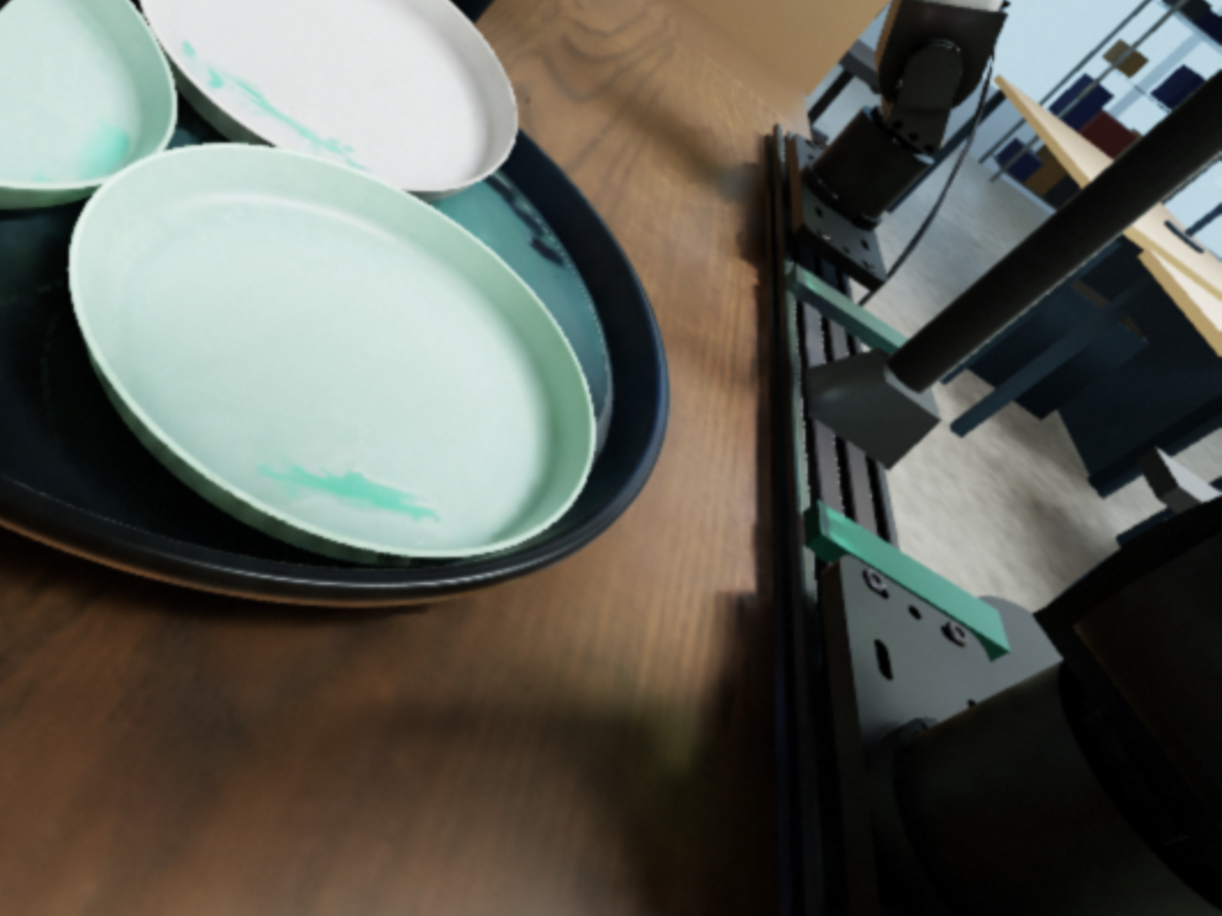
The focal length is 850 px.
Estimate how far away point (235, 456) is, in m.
0.249
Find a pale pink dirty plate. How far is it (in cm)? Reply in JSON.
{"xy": [424, 107], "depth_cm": 43.3}
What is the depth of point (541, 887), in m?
0.218
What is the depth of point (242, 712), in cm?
20.8
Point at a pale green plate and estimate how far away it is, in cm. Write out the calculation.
Pixel: (265, 325)
Edges: (73, 232), (581, 485)
Apparent size = sqrt((581 - 73)^2 + (485 - 232)^2) = 568 px
Actual size ≈ 18.2 cm
Distance = focal length * actual size / apparent size = 850 * 18.2 / 568 = 27.2 cm
